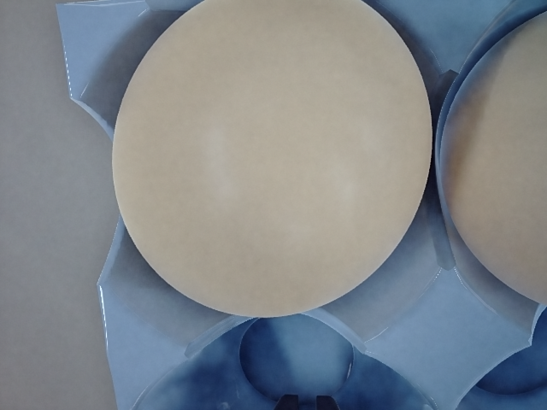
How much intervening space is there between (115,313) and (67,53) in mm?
36

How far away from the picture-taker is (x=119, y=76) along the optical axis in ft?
0.243

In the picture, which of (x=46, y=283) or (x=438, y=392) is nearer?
(x=438, y=392)

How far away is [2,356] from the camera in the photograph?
11.6 cm

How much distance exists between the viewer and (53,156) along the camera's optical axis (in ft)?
0.342

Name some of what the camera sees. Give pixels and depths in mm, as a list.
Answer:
- brown egg (213,159): 52 mm

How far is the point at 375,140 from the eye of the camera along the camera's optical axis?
0.052 m

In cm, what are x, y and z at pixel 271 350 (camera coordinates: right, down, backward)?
(0.0, 3.1, -11.6)

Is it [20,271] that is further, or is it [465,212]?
[20,271]

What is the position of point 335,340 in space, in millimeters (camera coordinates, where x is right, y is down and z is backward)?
(13, 28, -114)

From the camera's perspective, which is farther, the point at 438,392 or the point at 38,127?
the point at 38,127

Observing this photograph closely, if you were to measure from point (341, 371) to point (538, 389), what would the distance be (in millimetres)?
42

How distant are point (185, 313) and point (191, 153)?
0.037m

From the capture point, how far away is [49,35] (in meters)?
0.098

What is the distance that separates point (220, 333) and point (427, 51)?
5.0 centimetres

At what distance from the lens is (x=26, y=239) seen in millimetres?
109

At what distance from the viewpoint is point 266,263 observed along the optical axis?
5.7 cm

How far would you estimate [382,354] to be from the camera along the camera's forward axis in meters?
0.076
